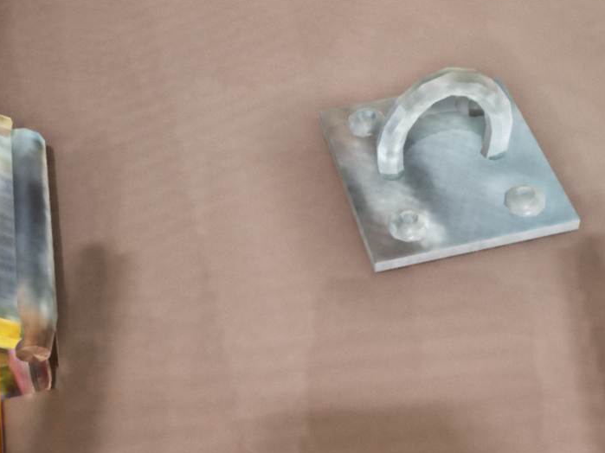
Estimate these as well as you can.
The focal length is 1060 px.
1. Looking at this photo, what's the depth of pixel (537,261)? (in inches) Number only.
5.3
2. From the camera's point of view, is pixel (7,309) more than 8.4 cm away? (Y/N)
Y
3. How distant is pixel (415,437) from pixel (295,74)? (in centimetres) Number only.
6.5
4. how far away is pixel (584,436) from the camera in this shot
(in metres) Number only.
0.118
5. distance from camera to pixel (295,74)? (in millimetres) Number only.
162
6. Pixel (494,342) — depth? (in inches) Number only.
5.0
